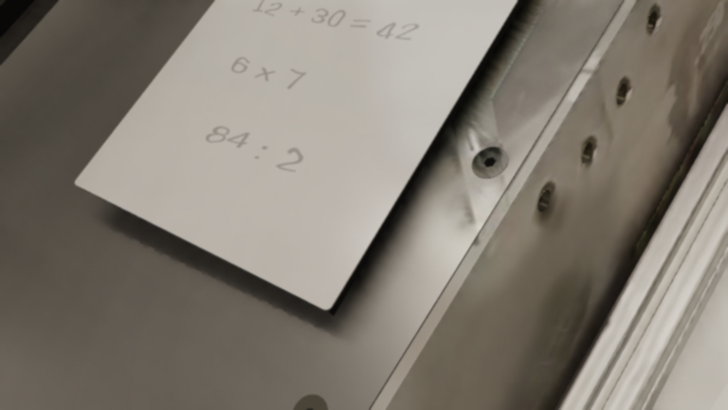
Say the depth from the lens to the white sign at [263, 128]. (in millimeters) 366 mm
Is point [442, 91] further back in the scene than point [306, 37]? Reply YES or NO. NO
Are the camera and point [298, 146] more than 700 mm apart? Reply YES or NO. NO
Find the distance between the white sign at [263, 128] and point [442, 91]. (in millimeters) 98 mm
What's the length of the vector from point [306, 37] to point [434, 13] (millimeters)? 76 mm
